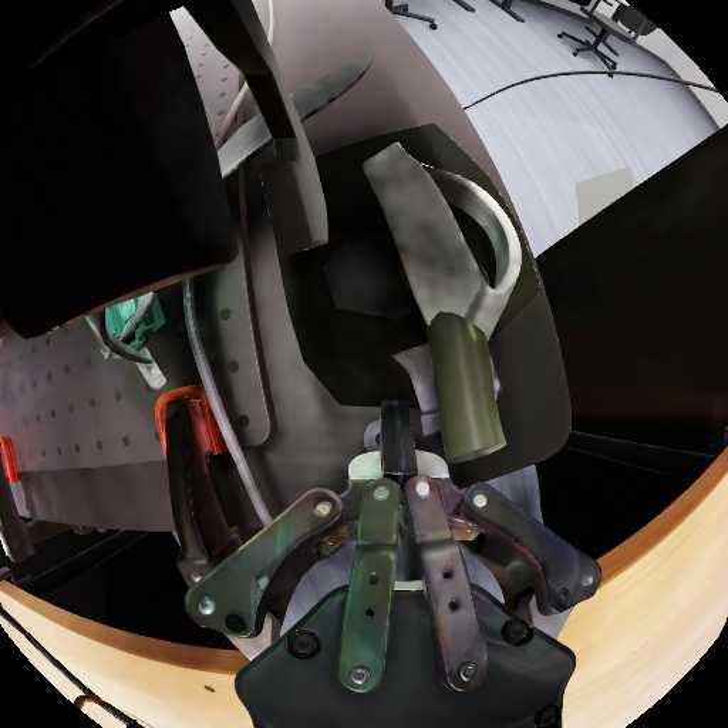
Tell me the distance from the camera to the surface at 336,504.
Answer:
about 8.7 cm
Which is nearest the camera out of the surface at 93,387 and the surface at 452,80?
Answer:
the surface at 93,387
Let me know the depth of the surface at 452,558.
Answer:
about 6.9 cm
